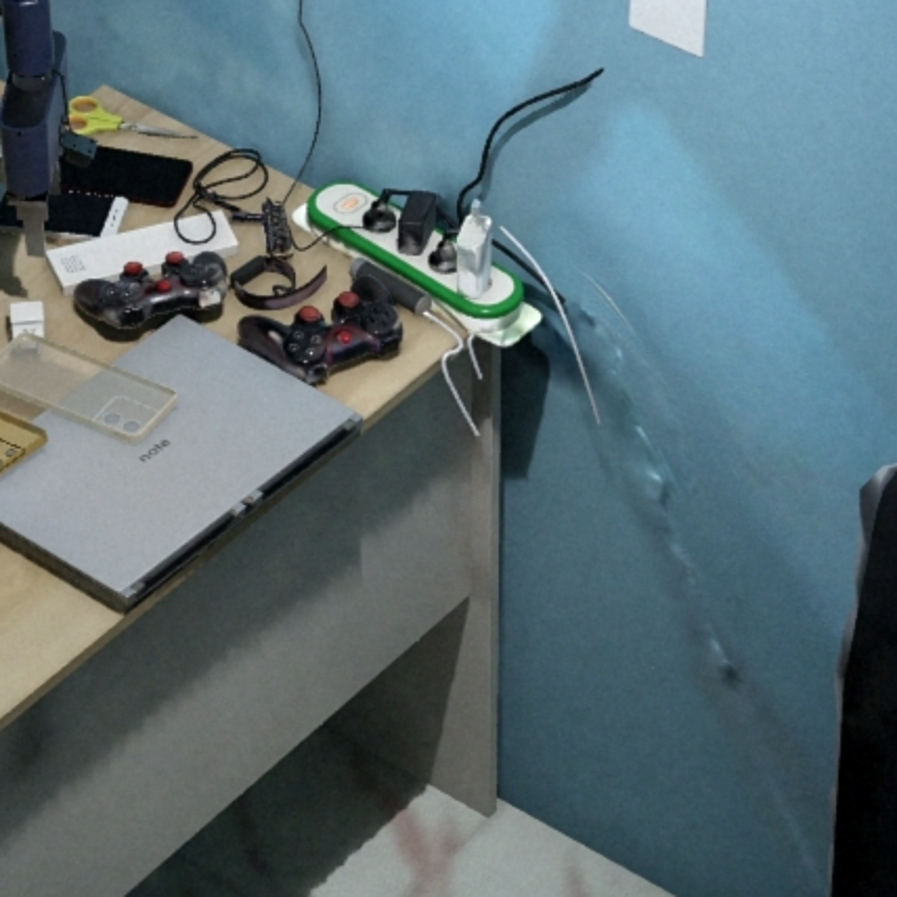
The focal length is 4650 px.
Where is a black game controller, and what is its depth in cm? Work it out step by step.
Position in the image: (204, 286)
Edge pixels: (79, 307), (227, 271)
Apparent size = √((227 - 79)² + (307 - 271)²) = 152 px
Physical size ≈ 15.1 cm
Distance = focal length · physical size / apparent size = 4650 · 15.1 / 152 = 461.9 cm
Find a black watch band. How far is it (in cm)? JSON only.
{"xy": [290, 300], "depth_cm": 461.7}
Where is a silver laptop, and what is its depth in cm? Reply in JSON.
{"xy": [93, 478], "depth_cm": 440.5}
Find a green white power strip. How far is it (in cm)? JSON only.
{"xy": [499, 323], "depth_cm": 457.4}
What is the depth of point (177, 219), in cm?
470.3
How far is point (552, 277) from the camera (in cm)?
461.9
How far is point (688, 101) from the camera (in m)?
4.369
